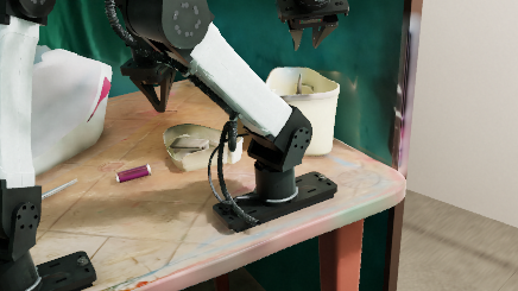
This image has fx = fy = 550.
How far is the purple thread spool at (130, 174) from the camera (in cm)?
97.4
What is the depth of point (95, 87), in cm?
117.1
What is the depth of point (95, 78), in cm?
119.2
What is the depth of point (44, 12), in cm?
63.6
